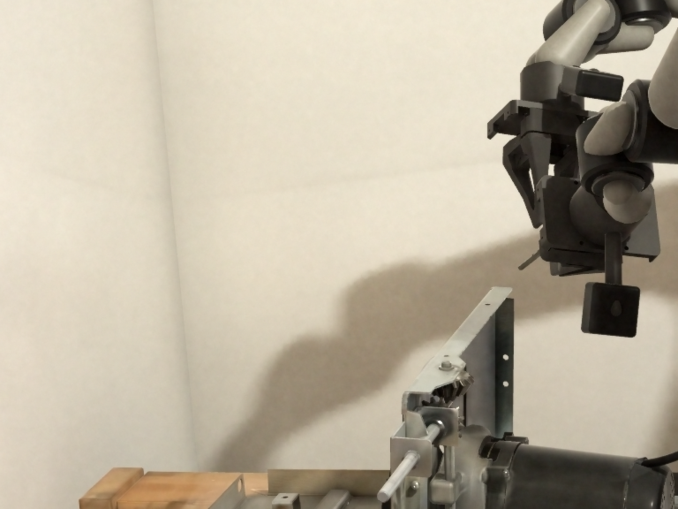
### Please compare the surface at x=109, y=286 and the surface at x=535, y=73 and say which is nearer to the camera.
the surface at x=535, y=73

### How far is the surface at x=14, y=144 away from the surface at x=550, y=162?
1.9 ft

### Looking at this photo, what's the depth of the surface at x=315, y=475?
7.5 ft

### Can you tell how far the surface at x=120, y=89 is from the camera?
8.8 ft

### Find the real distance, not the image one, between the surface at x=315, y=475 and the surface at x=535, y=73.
1.5 ft

